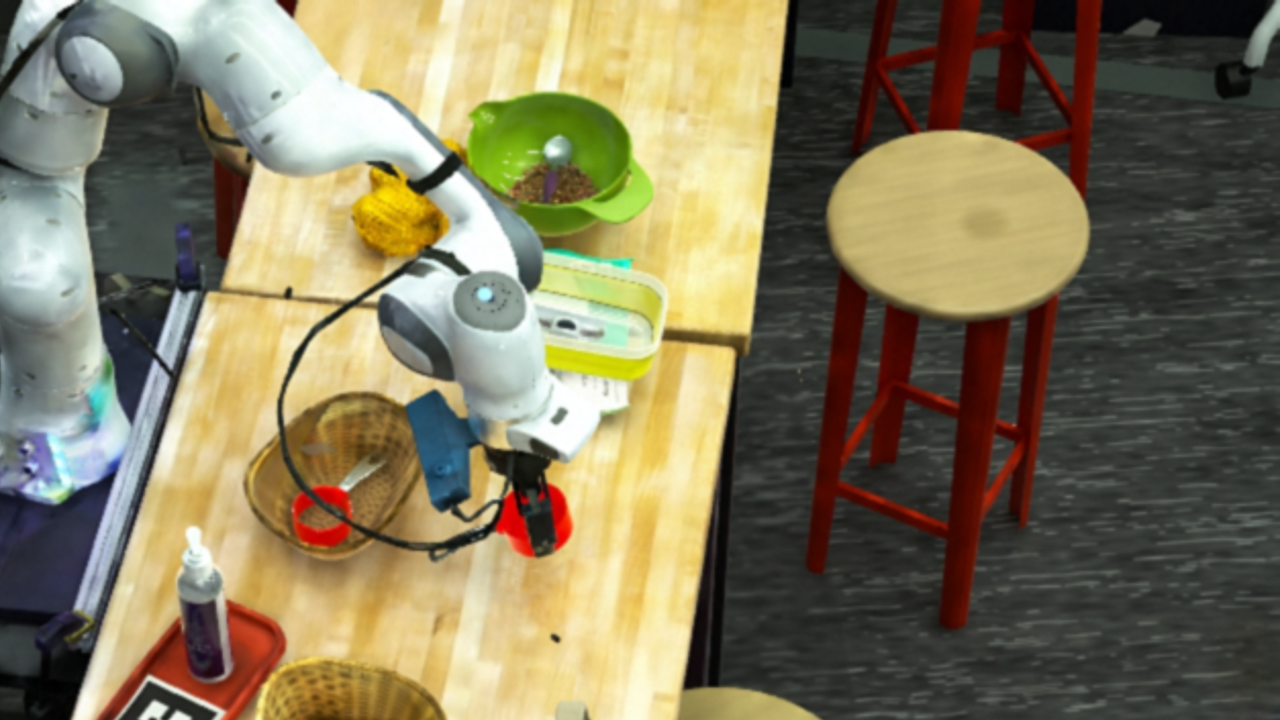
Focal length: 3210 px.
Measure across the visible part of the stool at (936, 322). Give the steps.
Physical span ≈ 55.2 cm
Endpoints: (893, 517), (978, 133)
Apparent span = √((978 − 893)² + (517 − 133)²) = 393 px
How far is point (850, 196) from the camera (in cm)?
415.5
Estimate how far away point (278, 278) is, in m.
3.64
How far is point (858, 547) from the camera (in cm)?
463.0
